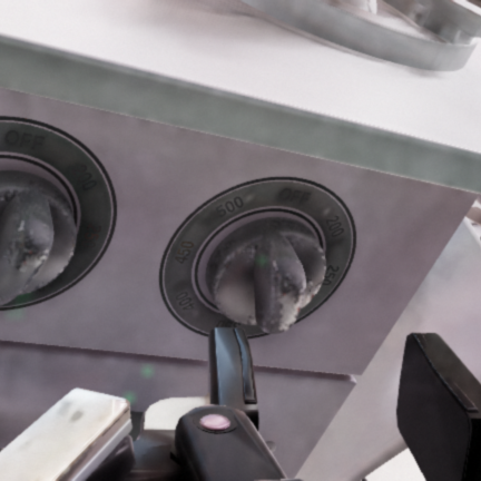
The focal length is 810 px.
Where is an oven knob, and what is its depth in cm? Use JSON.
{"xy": [265, 293], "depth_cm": 21.5}
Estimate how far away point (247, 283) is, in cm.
22.1
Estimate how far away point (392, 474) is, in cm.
150.0
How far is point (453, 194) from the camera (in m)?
0.235
